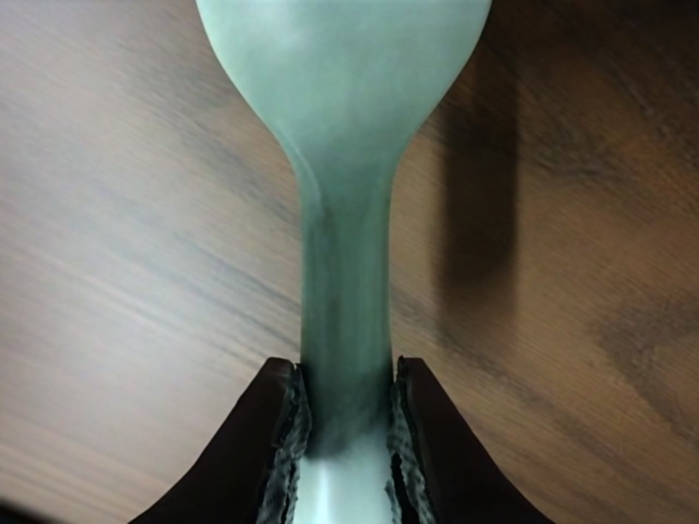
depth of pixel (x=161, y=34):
0.14 m
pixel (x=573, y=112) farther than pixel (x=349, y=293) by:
0.06 m
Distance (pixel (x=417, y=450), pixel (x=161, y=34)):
0.11 m
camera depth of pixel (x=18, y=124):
0.15 m
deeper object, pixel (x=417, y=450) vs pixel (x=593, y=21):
pixel (x=593, y=21)
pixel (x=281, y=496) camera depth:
0.07 m
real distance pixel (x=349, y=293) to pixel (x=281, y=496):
0.03 m
